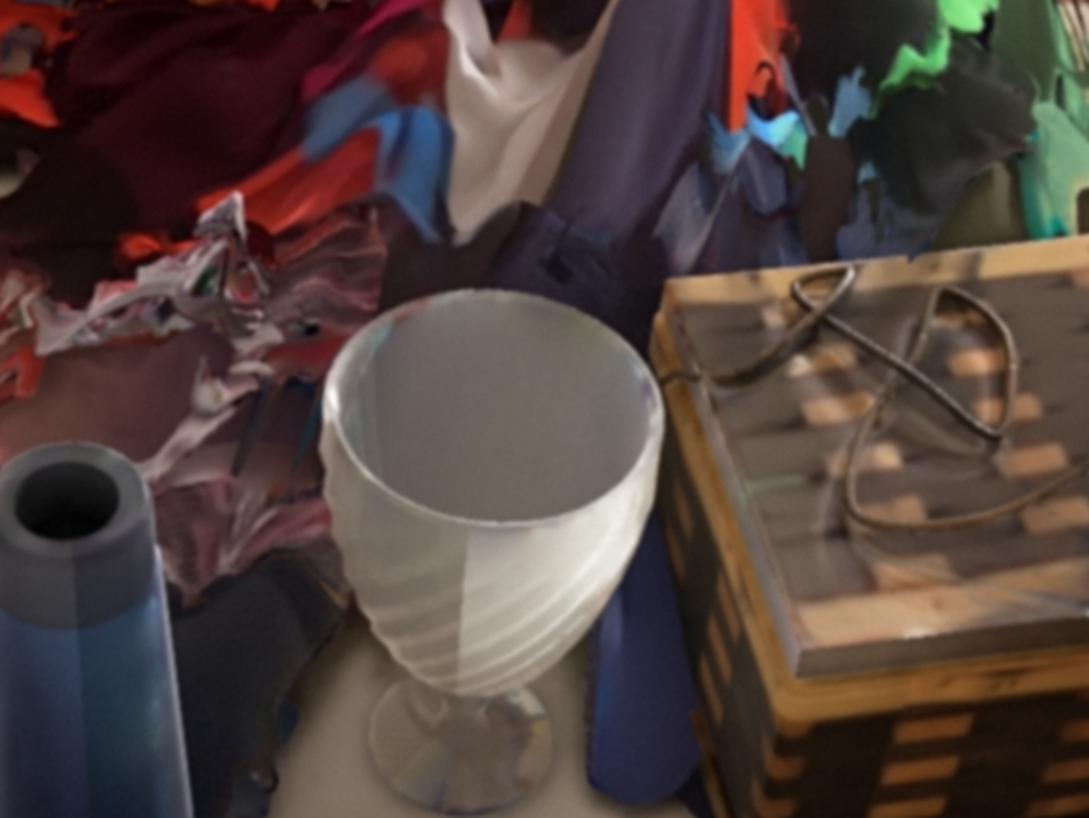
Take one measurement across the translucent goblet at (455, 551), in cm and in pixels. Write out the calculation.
Physical span ≈ 9.1 cm
Edge pixels: (336, 541), (627, 566)
Span in the image = √((627 - 336)² + (566 - 541)²) = 292 px
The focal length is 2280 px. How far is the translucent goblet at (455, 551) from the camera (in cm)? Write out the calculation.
Depth = focal length × physical span / span in the image = 2280 × 9.1 / 292 = 71.1 cm
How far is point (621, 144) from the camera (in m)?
0.974
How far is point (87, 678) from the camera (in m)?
0.657
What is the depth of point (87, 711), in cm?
66.6
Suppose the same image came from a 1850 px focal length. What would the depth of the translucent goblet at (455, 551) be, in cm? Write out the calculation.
Depth = focal length × physical span / span in the image = 1850 × 9.1 / 292 = 57.7 cm
